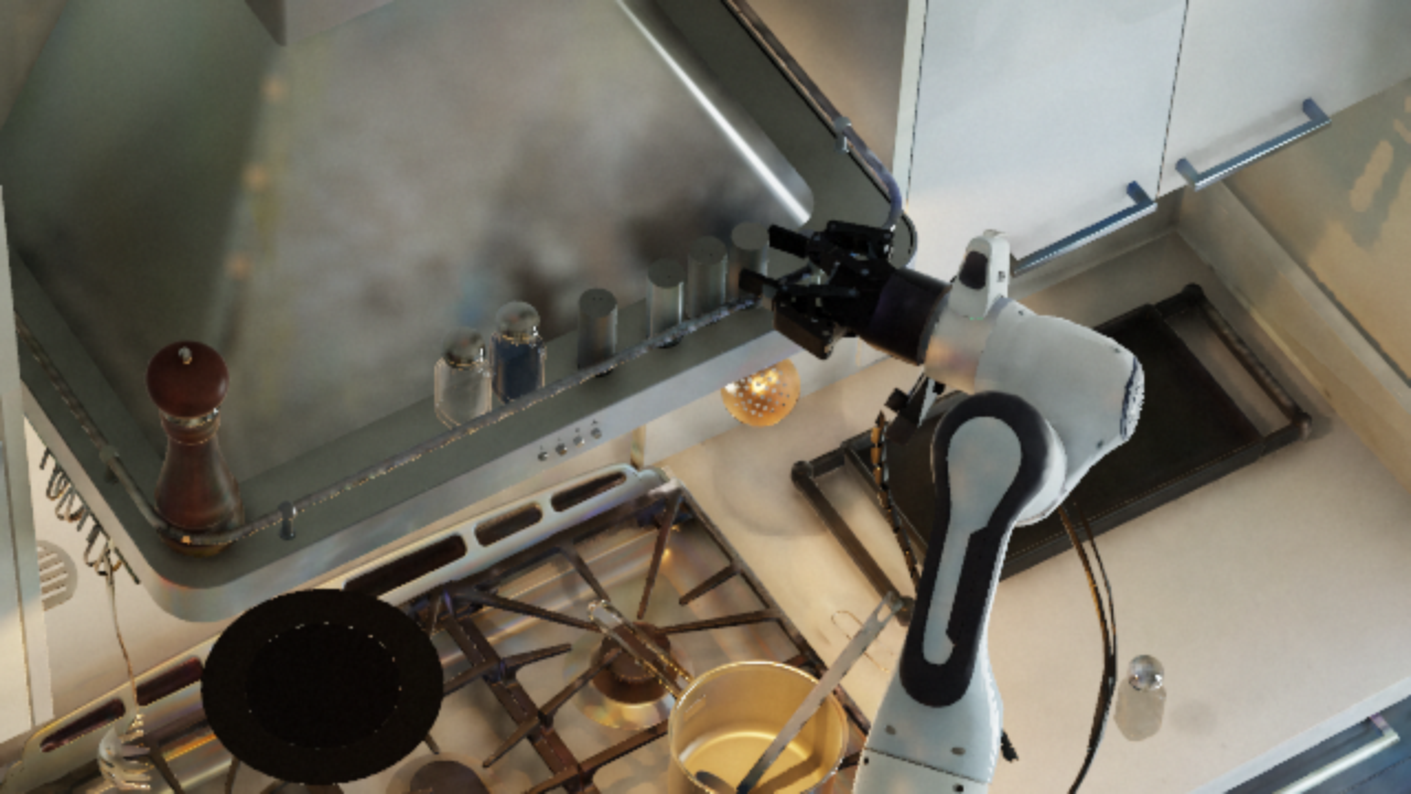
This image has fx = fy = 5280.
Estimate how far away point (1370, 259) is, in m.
5.404
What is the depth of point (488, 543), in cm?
532.1
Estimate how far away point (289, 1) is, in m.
4.261
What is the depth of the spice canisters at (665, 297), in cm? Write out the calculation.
Physical size ≈ 6.2 cm
Edges: (665, 258), (665, 328)
Size in the image = 328 − 258 = 70 px
Distance = focal length × physical size ÷ size in the image = 5280 × 6.2 ÷ 70 = 467.7 cm
